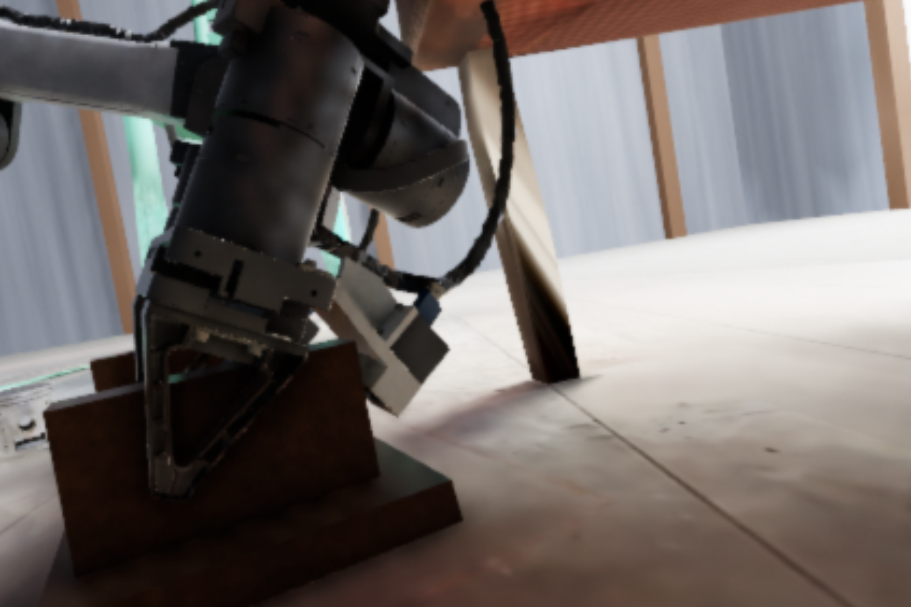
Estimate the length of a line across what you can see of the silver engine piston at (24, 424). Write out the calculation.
Actual size ≈ 5.9 cm
Edges: (16, 387), (30, 451)
Size in the image = √((30 − 16)² + (451 − 387)²) = 66 px
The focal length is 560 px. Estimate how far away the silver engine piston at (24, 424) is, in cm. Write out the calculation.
Depth = focal length × actual size / size in the image = 560 × 5.9 / 66 = 50.1 cm
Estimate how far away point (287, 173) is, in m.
0.23
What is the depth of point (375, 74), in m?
0.27
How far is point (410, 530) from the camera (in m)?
0.23
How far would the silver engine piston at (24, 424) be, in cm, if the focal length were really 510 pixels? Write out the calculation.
Depth = focal length × actual size / size in the image = 510 × 5.9 / 66 = 45.6 cm
